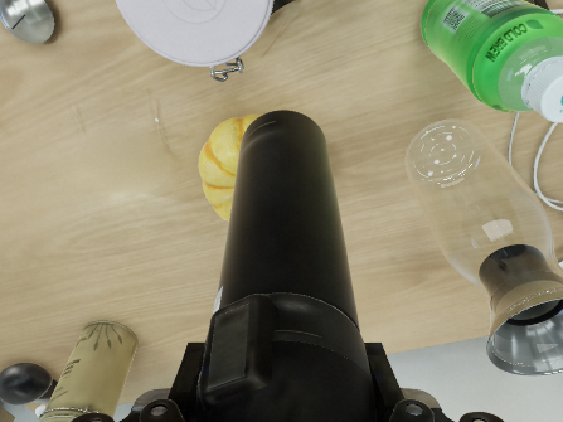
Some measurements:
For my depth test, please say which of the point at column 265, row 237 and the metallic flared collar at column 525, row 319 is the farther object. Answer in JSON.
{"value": "metallic flared collar at column 525, row 319"}
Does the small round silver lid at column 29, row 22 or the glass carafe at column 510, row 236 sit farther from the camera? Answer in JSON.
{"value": "small round silver lid"}
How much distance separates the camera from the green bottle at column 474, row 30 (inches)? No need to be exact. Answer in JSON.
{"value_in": 12}
